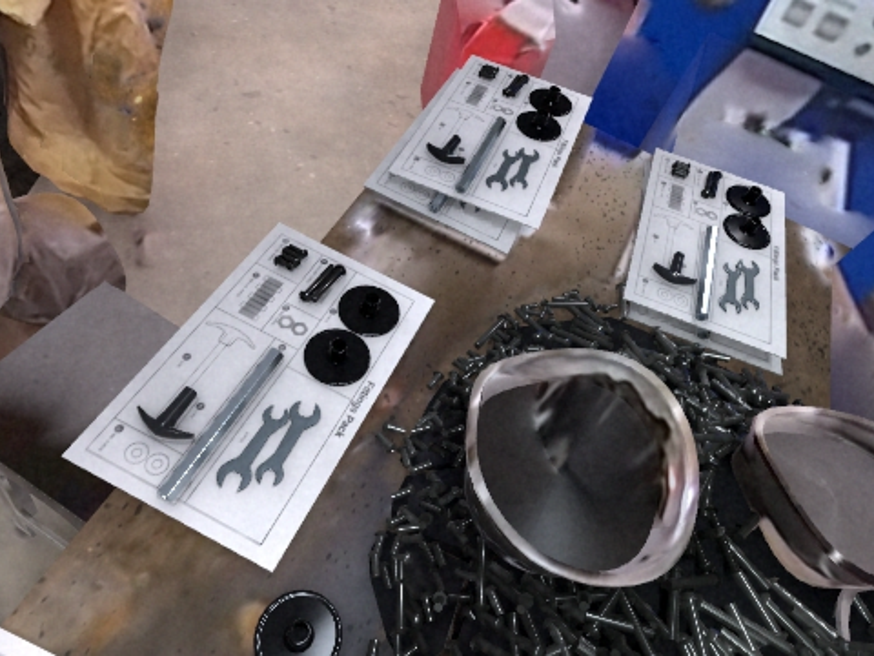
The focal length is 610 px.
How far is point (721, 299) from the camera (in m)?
0.85
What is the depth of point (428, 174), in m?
0.87
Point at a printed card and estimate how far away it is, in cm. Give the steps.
Pixel: (470, 119)
Edges: (431, 112), (564, 163)
Size in the image = sqrt((564 - 431)^2 + (163 - 112)^2) = 142 px
True size ≈ 22.4 cm
Depth = focal length * true size / size in the image = 610 * 22.4 / 142 = 96.2 cm
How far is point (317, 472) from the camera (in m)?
0.61
